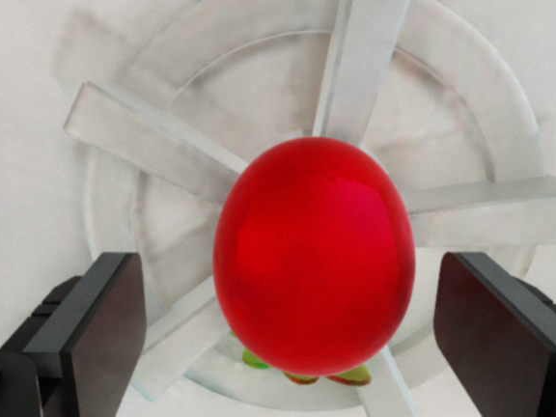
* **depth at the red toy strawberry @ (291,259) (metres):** 0.09
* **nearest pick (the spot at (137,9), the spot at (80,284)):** spot at (80,284)
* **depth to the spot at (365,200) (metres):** 0.09
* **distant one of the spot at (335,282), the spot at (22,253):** spot at (22,253)
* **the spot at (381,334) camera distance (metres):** 0.10
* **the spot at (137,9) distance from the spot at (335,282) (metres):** 0.09
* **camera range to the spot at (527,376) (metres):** 0.07
